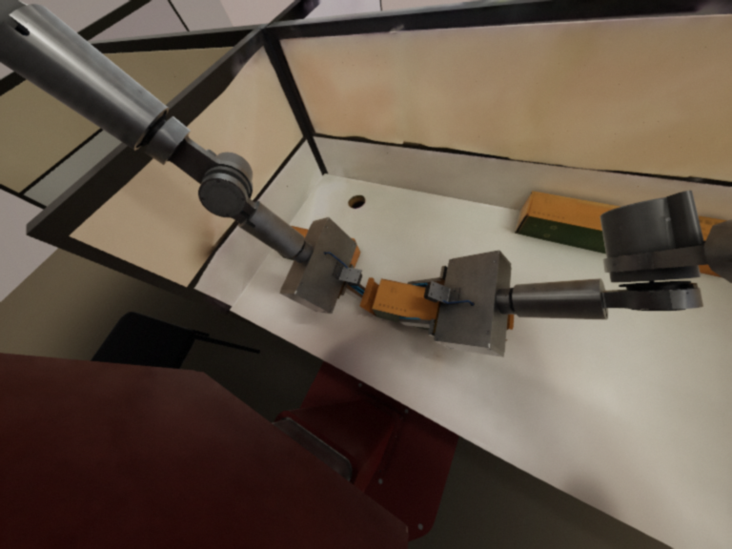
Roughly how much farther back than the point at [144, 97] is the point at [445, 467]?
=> 45.6 centimetres
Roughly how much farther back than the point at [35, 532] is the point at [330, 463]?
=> 19.9 centimetres
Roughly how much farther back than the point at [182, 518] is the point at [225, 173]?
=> 17.8 centimetres
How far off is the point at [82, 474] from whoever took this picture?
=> 10.0 centimetres
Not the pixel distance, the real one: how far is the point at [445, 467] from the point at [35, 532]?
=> 85.5 centimetres
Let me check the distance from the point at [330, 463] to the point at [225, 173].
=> 36.9 centimetres
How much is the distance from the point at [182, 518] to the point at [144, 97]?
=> 34.2 centimetres
